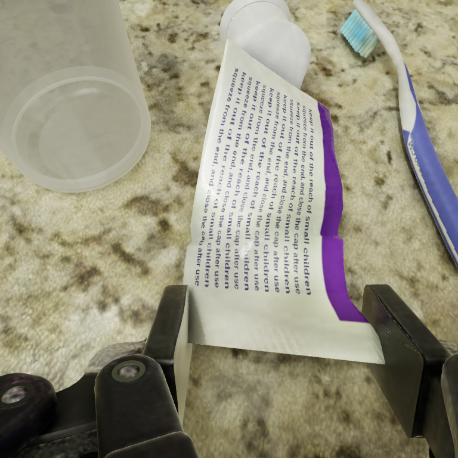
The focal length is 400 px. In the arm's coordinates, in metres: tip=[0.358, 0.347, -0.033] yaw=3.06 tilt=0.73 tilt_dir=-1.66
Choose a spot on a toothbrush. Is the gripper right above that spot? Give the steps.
Toothbrush: pixel (440, 200)
Where the gripper would land: (267, 323)
Offset right in the image: about 0.069 m
Offset up in the image: about 0.045 m
Image right, in the arm's axes = (cos(yaw), sin(yaw)) = (cos(3.06), sin(3.06)) = (-0.997, 0.082)
Image up, in the arm's axes = (-sin(yaw), cos(yaw)) = (-0.082, -0.997)
Move = offset right * image right + offset up * image up = 0.069 * (-0.997, 0.082) + 0.045 * (-0.082, -0.997) = (-0.072, -0.039) m
Target = tip + move = (0.358, 0.347) + (-0.072, -0.039) = (0.286, 0.308) m
Distance to move = sqrt((-0.072)^2 + (-0.039)^2) = 0.082 m
Lined up (within 0.02 m)? 0.082 >= 0.02, so no
